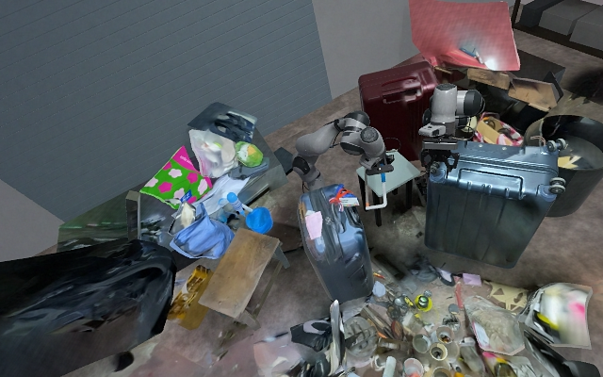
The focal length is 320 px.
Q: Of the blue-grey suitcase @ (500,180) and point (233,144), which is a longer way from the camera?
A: point (233,144)
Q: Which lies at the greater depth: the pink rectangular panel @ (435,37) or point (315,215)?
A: pink rectangular panel @ (435,37)
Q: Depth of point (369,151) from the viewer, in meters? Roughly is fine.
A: 1.3
